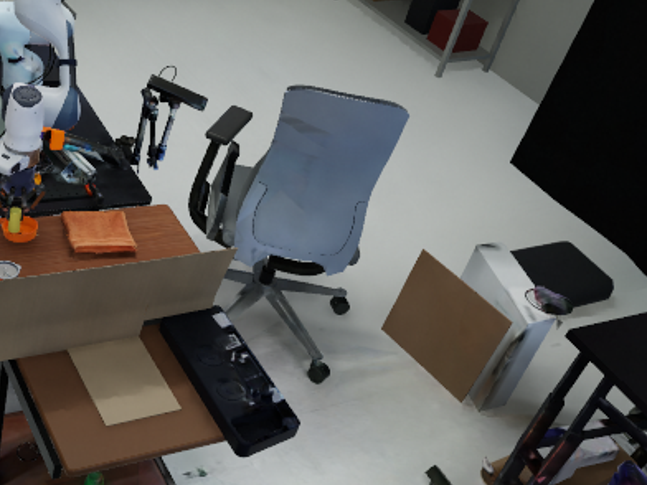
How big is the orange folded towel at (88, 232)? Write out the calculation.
Real size ≈ 16.7 cm
Edges: (66, 232), (128, 232)
Size in pixels = 128 - 66 = 62 px
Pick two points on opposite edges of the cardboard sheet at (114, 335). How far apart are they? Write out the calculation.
Real size ≈ 36.5 cm
Edges: (105, 265), (126, 422)
Size in pixels = √((126 - 105)² + (422 - 265)²) = 158 px
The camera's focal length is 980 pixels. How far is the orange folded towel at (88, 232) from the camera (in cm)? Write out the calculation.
Distance = focal length × real size / size in pixels = 980 × 16.7 / 62 = 264.0 cm
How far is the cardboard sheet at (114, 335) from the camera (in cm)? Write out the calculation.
Distance = focal length × real size / size in pixels = 980 × 36.5 / 158 = 226.4 cm
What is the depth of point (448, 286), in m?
3.436
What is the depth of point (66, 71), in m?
2.340
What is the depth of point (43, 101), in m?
2.328
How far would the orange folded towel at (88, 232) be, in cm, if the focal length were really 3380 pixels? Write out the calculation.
Distance = focal length × real size / size in pixels = 3380 × 16.7 / 62 = 910.4 cm
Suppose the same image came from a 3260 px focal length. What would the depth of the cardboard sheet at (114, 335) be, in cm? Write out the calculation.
Distance = focal length × real size / size in pixels = 3260 × 36.5 / 158 = 753.1 cm
